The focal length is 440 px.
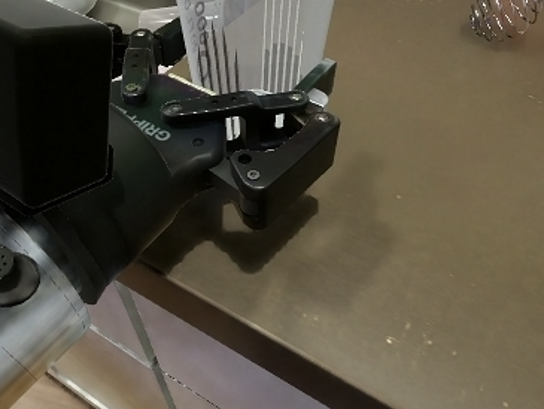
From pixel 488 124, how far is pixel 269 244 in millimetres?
182

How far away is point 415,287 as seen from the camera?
0.221 meters

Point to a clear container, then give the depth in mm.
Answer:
[276,2], 190 mm

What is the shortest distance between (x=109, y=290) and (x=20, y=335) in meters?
0.188

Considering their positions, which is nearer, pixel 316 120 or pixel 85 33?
pixel 85 33

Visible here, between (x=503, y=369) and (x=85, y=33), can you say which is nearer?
(x=85, y=33)

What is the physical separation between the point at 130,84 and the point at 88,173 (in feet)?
0.376

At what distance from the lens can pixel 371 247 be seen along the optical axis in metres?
0.235

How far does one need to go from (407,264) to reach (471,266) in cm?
3.3

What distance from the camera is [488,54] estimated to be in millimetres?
362

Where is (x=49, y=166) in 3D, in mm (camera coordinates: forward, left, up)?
(90, 45, 8)

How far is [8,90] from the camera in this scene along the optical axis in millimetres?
79

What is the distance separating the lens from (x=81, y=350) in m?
0.590

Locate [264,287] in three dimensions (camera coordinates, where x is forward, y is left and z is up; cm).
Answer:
(21.9, 0.4, -3.9)

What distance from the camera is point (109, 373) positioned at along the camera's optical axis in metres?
0.597

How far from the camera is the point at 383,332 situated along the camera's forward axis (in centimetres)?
20.6

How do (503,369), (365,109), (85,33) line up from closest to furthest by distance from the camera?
1. (85,33)
2. (503,369)
3. (365,109)

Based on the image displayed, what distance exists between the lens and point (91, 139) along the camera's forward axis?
0.316ft
